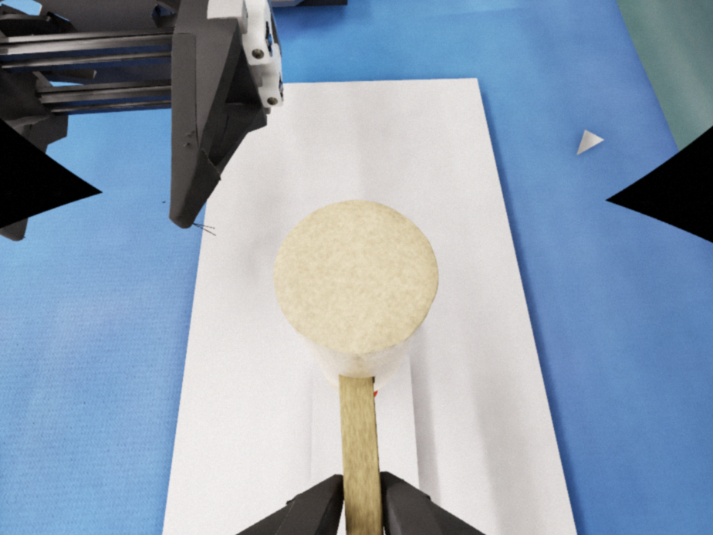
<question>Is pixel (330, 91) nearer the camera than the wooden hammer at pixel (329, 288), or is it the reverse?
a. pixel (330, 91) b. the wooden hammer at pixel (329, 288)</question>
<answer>b</answer>
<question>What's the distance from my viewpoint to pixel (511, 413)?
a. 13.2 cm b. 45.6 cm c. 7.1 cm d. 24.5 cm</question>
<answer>d</answer>
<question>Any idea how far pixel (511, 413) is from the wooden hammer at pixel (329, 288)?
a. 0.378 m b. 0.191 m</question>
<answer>b</answer>
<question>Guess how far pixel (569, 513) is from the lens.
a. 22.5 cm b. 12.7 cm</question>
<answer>a</answer>
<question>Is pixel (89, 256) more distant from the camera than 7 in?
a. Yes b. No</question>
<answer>a</answer>
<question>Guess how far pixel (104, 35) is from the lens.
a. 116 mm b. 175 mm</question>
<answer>b</answer>
